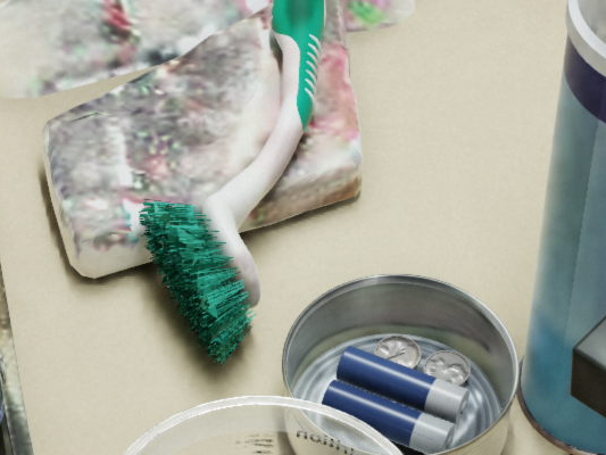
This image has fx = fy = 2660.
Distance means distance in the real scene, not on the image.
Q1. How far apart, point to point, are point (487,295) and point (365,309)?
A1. Roughly 57 millimetres.

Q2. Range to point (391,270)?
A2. Roughly 1052 millimetres.

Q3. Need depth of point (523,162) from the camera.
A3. Roughly 1093 millimetres.

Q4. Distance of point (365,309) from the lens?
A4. Roughly 1015 millimetres.

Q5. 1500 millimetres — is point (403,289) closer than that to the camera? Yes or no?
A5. Yes.

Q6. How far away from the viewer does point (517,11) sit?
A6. Roughly 1152 millimetres.

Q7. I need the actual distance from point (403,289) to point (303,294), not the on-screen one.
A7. Roughly 50 millimetres.

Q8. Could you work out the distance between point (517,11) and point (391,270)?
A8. Roughly 160 millimetres.

